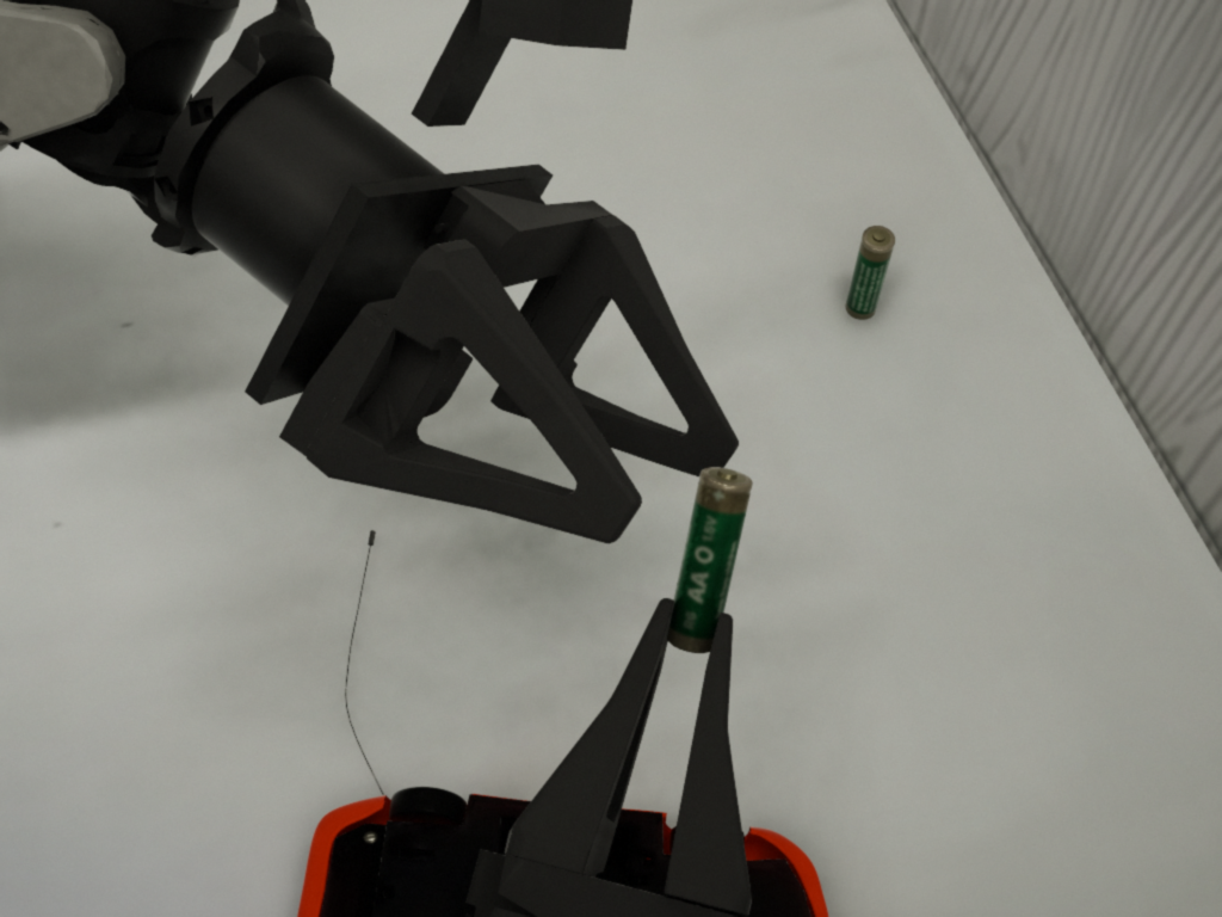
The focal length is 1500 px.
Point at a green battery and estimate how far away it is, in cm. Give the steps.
Location: (707, 579)
Edge pixels: (688, 651), (728, 469)
Span in the image = sqrt((728 - 688)^2 + (651 - 469)^2) = 186 px
True span: about 5.1 cm
Distance from the camera = focal length * true span / span in the image = 1500 * 5.1 / 186 = 41.1 cm
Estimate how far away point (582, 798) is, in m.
0.365
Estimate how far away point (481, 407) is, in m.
0.648
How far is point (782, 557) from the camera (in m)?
0.612
